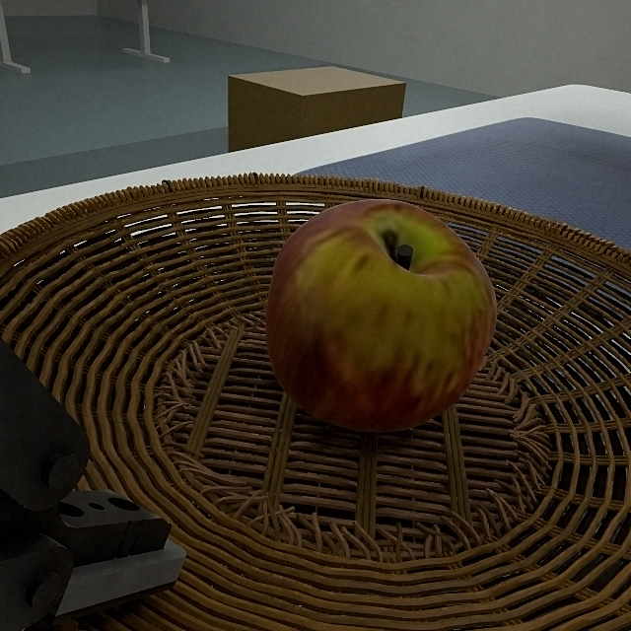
The apple near x=418, y=302 and the point at x=540, y=320 differ in depth, and the closer of them is the apple near x=418, y=302.
Measured from the camera, the point at x=511, y=303 is twenty-nine centimetres away.
Of the point at x=484, y=389 and the point at x=298, y=152, the more remote from the camera is the point at x=298, y=152.
